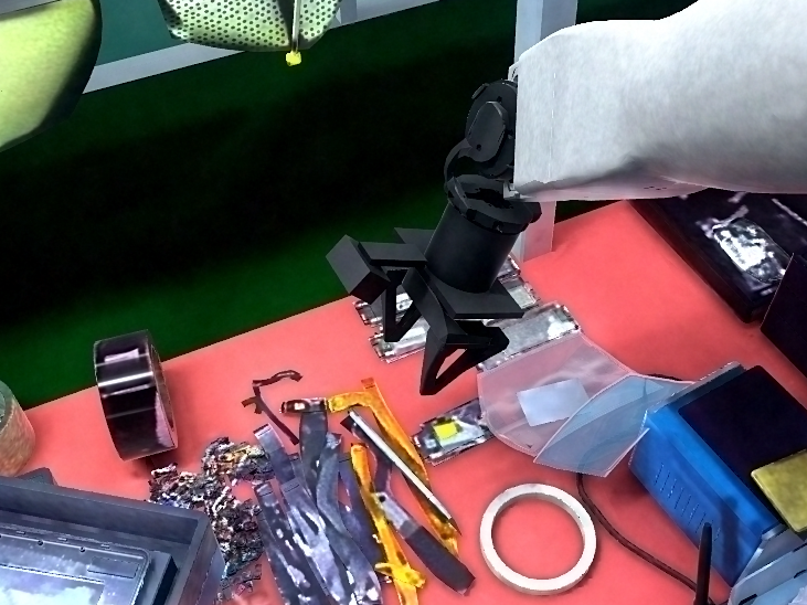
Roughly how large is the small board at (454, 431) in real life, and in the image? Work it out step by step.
Actual size ≈ 7.4 cm
Endpoints: (417, 450), (483, 417)
Apparent size = √((483 − 417)² + (450 − 417)²) = 74 px
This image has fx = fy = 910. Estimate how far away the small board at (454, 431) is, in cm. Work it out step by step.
Distance from the camera = focal length × actual size ÷ apparent size = 910 × 7.4 ÷ 74 = 91.0 cm
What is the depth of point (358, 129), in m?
1.190
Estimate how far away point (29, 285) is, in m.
1.012
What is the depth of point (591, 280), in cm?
101.4
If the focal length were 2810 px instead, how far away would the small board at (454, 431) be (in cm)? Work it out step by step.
Distance from the camera = focal length × actual size ÷ apparent size = 2810 × 7.4 ÷ 74 = 281.0 cm
